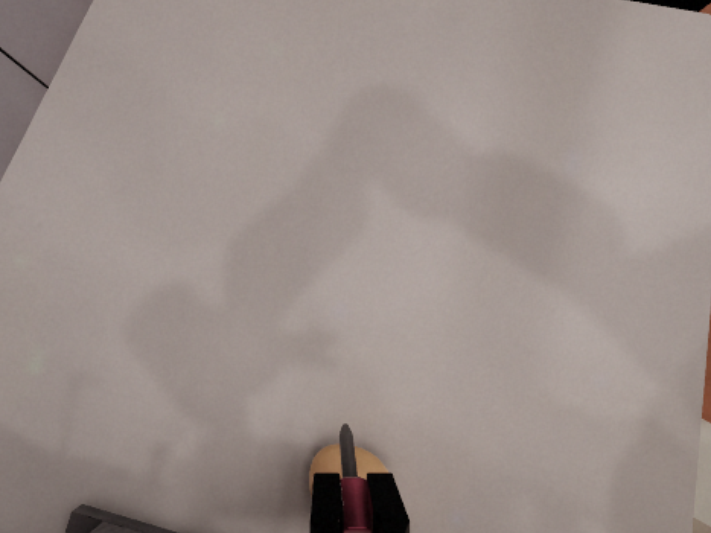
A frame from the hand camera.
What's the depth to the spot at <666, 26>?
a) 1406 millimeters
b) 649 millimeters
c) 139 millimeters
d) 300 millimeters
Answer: d
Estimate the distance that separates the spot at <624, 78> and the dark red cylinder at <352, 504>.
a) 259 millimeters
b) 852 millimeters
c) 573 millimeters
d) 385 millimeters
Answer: d
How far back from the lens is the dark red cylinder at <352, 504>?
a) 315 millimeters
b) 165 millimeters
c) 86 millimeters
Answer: c
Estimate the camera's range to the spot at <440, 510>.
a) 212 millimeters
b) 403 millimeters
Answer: a
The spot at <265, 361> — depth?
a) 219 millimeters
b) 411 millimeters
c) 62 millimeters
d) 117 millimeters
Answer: a
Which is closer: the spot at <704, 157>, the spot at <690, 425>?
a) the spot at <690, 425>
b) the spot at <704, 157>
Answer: a
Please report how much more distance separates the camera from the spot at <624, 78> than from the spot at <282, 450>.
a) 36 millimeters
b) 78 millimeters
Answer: b
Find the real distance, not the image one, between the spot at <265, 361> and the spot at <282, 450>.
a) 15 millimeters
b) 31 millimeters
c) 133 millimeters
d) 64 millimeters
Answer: d
